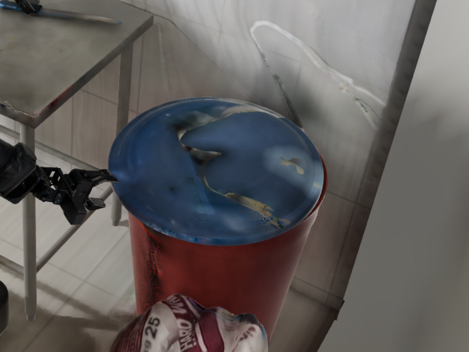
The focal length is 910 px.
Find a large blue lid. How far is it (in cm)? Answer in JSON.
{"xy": [263, 185], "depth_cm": 232.8}
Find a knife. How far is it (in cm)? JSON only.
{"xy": [93, 18], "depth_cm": 260.2}
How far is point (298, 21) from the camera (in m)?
2.46
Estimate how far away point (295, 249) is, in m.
2.44
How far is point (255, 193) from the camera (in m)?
2.31
